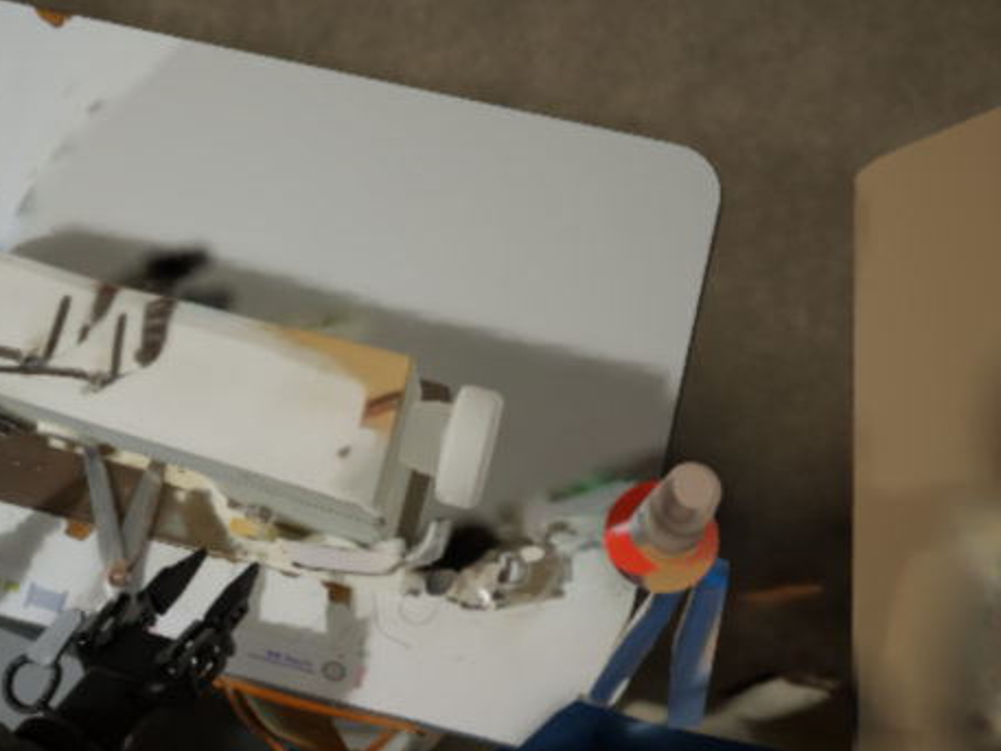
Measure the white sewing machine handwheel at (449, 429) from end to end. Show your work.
Physical size ≈ 6.5 cm
Endpoints: (435, 489), (460, 389)
Size in pixels = √((460 − 435)² + (489 − 389)²) = 103 px
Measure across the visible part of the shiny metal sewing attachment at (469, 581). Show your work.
Physical size ≈ 9.5 cm
Endpoints: (425, 581), (549, 581)
Size in pixels = 549 − 425 = 124 px
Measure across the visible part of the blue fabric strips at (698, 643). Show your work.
Physical size ≈ 3.1 cm
Endpoints: (674, 639), (716, 646)
Size in pixels = √((716 − 674)² + (646 − 639)²) = 43 px
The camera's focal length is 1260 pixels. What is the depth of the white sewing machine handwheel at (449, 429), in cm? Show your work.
Distance from the camera = focal length × physical size / size in pixels = 1260 × 6.5 / 103 = 79.5 cm
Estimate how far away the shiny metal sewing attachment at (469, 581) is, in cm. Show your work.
Distance from the camera = focal length × physical size / size in pixels = 1260 × 9.5 / 124 = 96.5 cm
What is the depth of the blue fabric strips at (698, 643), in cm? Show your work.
Distance from the camera = focal length × physical size / size in pixels = 1260 × 3.1 / 43 = 90.8 cm
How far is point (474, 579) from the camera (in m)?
0.970
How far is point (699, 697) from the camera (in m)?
0.936
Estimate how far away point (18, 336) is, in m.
0.780
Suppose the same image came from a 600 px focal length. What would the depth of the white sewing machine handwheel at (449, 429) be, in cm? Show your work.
Distance from the camera = focal length × physical size / size in pixels = 600 × 6.5 / 103 = 37.9 cm
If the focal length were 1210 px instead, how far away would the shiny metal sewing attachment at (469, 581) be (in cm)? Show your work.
Distance from the camera = focal length × physical size / size in pixels = 1210 × 9.5 / 124 = 92.7 cm
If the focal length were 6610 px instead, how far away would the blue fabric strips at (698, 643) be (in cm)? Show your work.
Distance from the camera = focal length × physical size / size in pixels = 6610 × 3.1 / 43 = 476.5 cm
